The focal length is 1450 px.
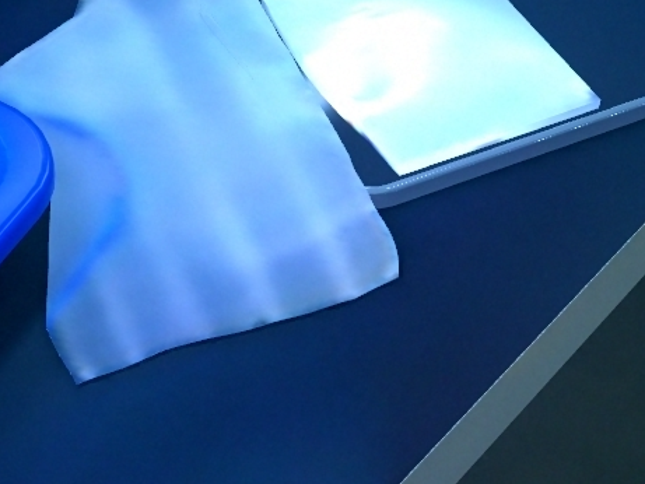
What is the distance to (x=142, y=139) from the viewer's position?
465 millimetres

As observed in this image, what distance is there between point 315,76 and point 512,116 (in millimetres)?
67

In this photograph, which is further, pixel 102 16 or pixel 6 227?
pixel 102 16

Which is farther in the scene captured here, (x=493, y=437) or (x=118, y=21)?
(x=118, y=21)

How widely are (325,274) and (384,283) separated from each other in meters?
0.017

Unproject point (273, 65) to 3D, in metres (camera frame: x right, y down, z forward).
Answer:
(-0.016, -0.059, 0.486)

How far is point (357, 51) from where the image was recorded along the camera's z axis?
19.18 inches

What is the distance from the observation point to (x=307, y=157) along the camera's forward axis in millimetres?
455

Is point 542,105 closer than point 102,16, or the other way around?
point 542,105

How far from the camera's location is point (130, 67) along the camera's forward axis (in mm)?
491

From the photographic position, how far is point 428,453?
0.382 m

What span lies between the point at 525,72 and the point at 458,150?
0.157 feet

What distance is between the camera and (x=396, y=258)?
0.431 metres

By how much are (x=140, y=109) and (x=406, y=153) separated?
8.8 centimetres

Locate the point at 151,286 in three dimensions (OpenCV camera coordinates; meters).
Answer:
(-0.049, 0.013, 0.419)

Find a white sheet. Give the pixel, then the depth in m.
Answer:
[255,172], 0.454 m

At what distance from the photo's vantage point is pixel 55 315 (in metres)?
0.411

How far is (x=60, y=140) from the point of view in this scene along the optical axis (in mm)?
463
